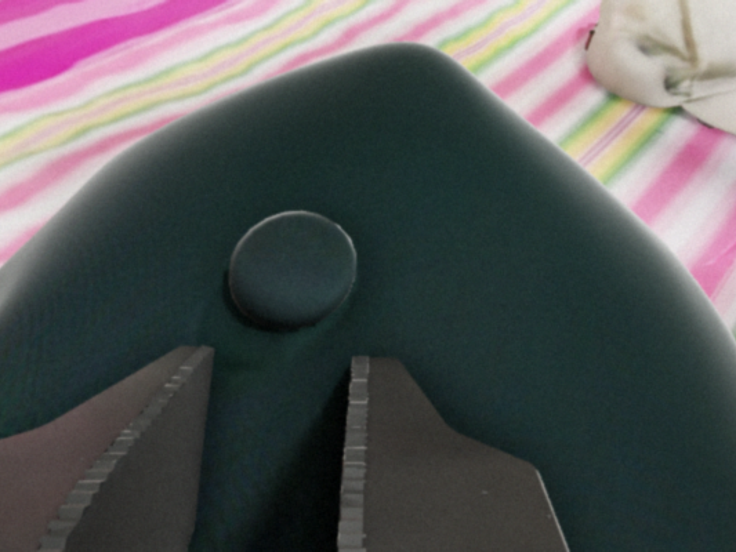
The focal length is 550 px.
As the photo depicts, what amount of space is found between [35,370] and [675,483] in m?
0.074

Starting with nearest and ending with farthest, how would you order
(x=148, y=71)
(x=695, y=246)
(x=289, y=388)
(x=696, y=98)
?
1. (x=289, y=388)
2. (x=695, y=246)
3. (x=696, y=98)
4. (x=148, y=71)

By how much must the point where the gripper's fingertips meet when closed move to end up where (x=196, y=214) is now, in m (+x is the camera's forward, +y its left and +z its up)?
(0.000, 0.014, 0.018)

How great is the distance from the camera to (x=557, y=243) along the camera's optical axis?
71mm

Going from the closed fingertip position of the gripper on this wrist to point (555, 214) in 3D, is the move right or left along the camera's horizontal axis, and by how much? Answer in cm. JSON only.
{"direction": "right", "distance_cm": 3.5}

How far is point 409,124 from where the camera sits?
79mm

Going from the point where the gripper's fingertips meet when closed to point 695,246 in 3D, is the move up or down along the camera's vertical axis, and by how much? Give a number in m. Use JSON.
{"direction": "up", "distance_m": 0.035}

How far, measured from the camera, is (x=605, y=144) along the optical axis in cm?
57.0

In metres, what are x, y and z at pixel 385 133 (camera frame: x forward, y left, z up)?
(0.078, -0.003, 0.020)

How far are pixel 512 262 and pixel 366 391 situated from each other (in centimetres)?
2.7

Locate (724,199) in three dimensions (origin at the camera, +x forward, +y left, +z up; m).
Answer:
(0.526, -0.338, 0.073)

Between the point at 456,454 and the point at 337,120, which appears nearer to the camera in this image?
the point at 456,454

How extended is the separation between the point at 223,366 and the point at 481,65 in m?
0.661

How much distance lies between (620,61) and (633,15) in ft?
0.156

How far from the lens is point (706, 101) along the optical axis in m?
0.592

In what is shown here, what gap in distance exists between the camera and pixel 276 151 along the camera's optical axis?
0.079 meters

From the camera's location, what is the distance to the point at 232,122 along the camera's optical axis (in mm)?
89

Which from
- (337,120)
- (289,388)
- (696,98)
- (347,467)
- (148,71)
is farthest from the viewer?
(148,71)

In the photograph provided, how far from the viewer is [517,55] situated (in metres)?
0.667

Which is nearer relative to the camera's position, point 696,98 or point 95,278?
point 95,278

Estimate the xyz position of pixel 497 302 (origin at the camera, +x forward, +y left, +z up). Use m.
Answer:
(0.064, -0.015, -0.003)

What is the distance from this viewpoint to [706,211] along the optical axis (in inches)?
20.23

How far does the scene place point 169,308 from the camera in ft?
0.222

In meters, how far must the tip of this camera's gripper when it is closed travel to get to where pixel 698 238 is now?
0.516

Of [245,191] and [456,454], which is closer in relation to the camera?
[456,454]

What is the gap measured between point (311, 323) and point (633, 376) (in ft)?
0.122
